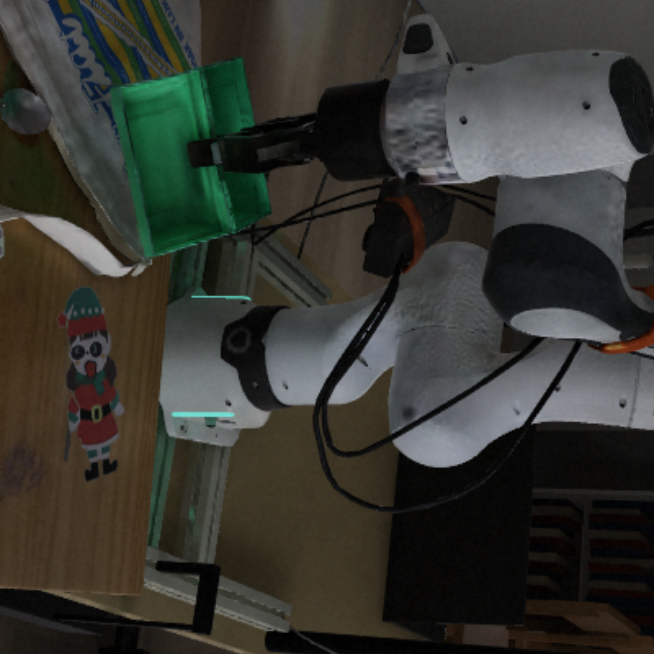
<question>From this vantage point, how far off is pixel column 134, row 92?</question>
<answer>39.2 inches.</answer>
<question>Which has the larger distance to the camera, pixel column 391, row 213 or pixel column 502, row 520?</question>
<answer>Pixel column 502, row 520.</answer>
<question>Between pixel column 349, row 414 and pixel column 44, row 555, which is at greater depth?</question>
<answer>Pixel column 349, row 414.</answer>
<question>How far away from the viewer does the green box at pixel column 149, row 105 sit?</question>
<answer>40.4 inches.</answer>
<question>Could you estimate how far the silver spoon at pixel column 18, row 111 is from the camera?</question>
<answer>38.6 inches.</answer>
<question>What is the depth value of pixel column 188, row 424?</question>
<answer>59.0 inches.</answer>
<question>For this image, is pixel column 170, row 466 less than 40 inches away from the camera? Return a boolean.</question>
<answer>False</answer>
